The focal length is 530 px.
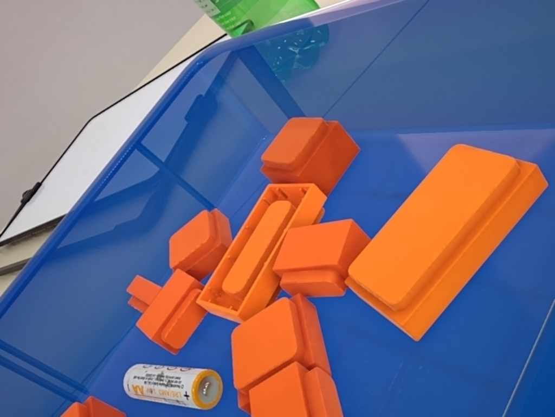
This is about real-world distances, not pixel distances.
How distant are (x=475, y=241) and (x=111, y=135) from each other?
456mm

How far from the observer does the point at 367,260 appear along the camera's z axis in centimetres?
17.0

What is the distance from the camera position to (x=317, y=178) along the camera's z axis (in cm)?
22.8

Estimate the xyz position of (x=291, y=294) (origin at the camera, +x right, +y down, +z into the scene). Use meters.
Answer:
(0.005, 0.032, 0.199)

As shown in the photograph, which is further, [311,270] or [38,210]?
[38,210]

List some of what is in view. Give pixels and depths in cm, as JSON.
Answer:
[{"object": "long orange block", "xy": [477, 213], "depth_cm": 15.5}, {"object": "white battery", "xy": [145, 380], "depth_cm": 21.1}, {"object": "stepped orange block", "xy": [163, 324], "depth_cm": 22.7}, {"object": "square dark orange block", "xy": [311, 160], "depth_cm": 22.5}]

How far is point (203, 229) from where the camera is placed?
25.7 centimetres

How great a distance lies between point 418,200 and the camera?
6.80 inches

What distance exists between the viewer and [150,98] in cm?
53.7

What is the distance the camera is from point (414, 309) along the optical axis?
6.01 inches

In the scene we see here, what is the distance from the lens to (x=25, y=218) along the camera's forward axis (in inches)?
21.48

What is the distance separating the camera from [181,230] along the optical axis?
27.1cm

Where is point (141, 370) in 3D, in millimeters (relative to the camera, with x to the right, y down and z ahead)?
(-56, 67, 218)

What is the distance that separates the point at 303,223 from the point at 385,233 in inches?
1.96

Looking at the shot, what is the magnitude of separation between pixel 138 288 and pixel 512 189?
0.178 meters

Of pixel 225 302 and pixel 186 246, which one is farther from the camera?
pixel 186 246

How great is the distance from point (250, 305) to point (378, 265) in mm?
57

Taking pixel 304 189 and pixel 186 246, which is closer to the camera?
pixel 304 189
